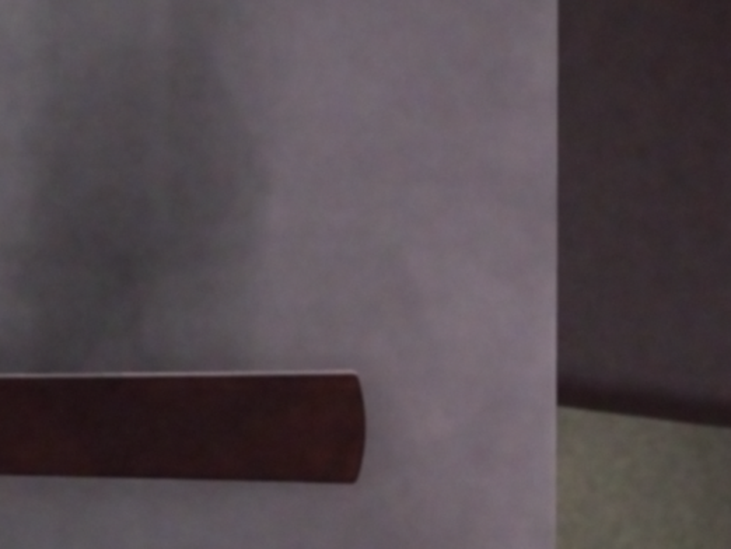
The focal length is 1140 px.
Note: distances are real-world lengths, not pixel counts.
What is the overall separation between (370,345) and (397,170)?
3.0cm

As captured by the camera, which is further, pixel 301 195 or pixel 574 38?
pixel 574 38

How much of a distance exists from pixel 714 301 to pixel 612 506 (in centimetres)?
31.5

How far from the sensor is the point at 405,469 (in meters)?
0.195

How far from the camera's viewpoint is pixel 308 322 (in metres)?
0.195

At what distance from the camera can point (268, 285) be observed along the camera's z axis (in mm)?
195

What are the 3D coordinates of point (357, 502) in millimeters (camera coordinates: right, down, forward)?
(-1, 39, 195)

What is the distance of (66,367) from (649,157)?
1.416 ft

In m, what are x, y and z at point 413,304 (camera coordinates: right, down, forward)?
(0.008, 0.005, 0.195)

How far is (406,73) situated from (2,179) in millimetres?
70

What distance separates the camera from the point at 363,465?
19.5 centimetres

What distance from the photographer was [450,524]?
19.5 cm

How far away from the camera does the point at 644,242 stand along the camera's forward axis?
0.573 metres

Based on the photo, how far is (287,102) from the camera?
19.5cm

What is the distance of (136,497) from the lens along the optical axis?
194 millimetres

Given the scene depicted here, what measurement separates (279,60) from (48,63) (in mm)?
39

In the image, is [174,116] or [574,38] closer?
[174,116]

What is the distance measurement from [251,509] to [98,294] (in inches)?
1.76

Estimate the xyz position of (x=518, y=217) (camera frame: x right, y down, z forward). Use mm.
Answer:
(26, -10, 195)

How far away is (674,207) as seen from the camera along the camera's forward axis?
0.573 meters
